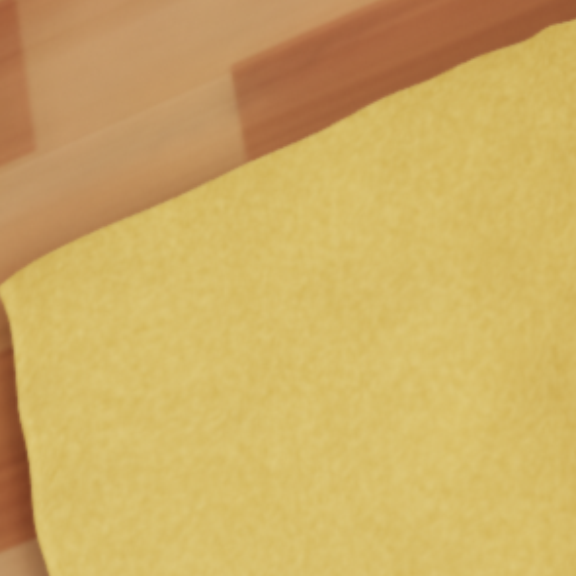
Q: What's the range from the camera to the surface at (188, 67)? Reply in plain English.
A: The camera is 48.5 cm from the surface at (188, 67).
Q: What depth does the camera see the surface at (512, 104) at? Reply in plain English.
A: Its depth is about 44.3 cm.
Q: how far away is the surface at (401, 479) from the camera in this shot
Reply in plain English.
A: The depth is 42.8 cm.
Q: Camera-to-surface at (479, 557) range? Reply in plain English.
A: Estimated at 41.8 cm.
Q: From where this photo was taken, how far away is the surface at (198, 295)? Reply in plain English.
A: 45.7 cm.
